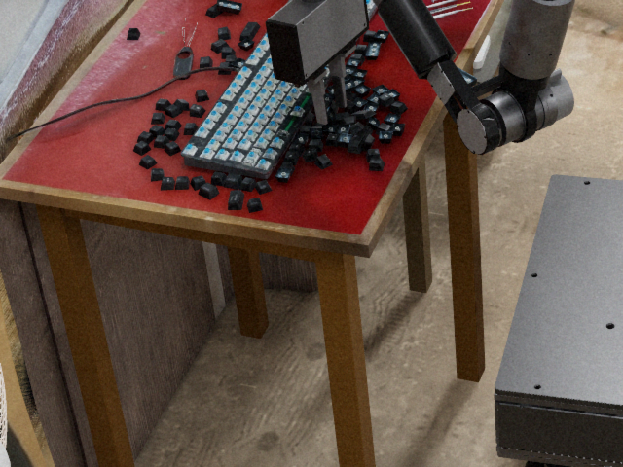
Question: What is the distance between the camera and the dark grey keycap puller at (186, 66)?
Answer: approximately 250 centimeters

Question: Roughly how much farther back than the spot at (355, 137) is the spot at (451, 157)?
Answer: approximately 44 centimeters

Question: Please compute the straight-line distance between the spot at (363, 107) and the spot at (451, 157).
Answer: approximately 41 centimeters

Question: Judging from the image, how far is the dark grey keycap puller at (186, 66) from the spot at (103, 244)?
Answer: approximately 38 centimeters

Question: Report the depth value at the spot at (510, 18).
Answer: approximately 196 centimeters

